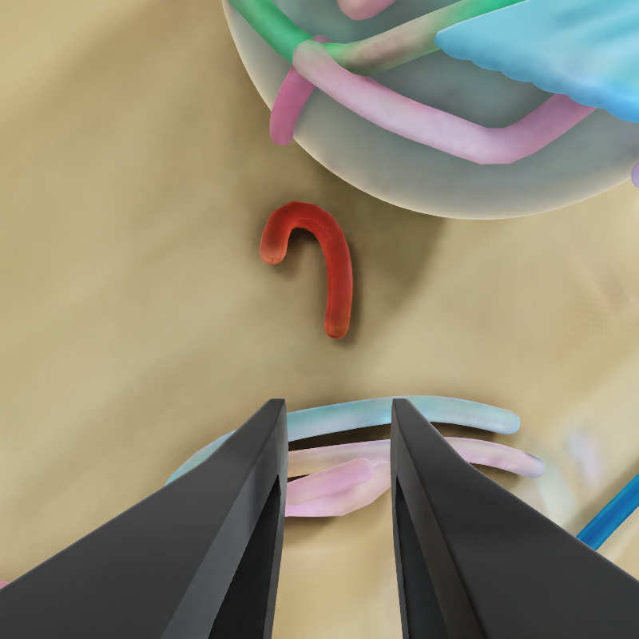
**Could you estimate how far the red hooked rod at x=271, y=248 is from the fingertips of the gripper? Roughly is fine.**
0.05 metres

**What lateral offset do the fingertips have to make up to be aligned with the long blue strand at x=593, y=540? Roughly is fine.**
0.07 metres right

**Compare the surface at x=497, y=200 and the surface at x=511, y=471: which is nearer the fingertips?**
the surface at x=497, y=200

**wrist camera: gripper needs up or down to point at the long blue strand at x=593, y=540?**
down

**What's the along-axis gap between the gripper tips and the long blue strand at x=593, y=540? Roughly is fine.**
0.03 metres

